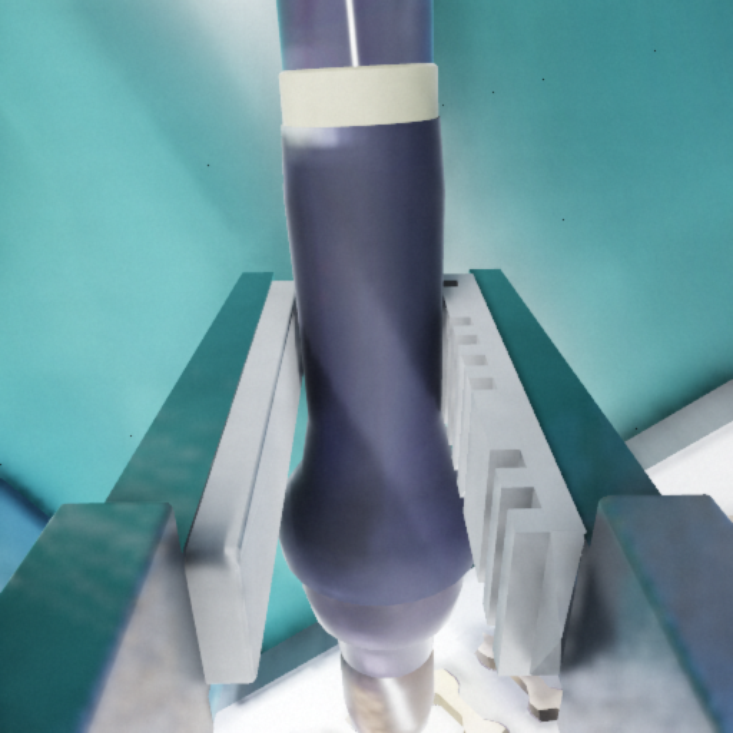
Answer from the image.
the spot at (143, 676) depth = 3.0 centimetres.
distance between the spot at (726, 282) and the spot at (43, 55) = 10.0 centimetres.
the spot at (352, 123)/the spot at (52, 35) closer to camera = The spot at (352, 123).
